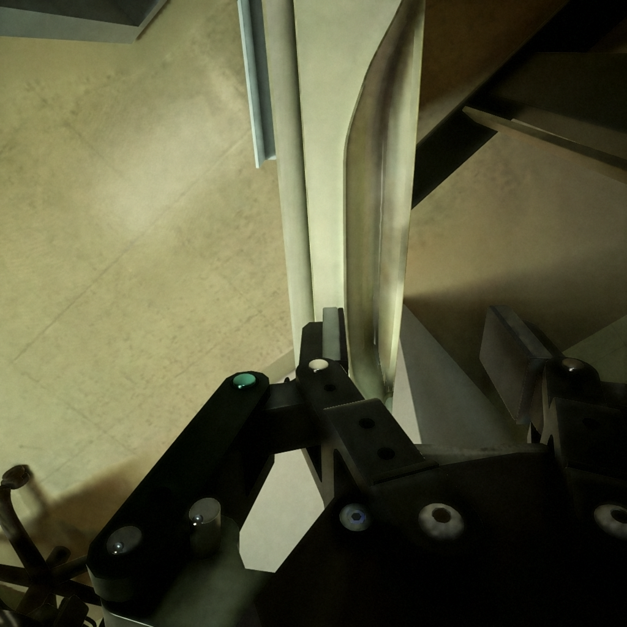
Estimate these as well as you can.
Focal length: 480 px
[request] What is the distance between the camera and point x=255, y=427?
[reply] 12 cm.
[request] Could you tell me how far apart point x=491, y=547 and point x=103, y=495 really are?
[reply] 163 cm.
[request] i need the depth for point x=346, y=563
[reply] 7 cm.
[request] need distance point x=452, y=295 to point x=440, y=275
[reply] 6 cm.
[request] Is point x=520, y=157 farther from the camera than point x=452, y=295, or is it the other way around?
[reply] Point x=452, y=295.
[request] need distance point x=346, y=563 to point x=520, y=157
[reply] 101 cm.
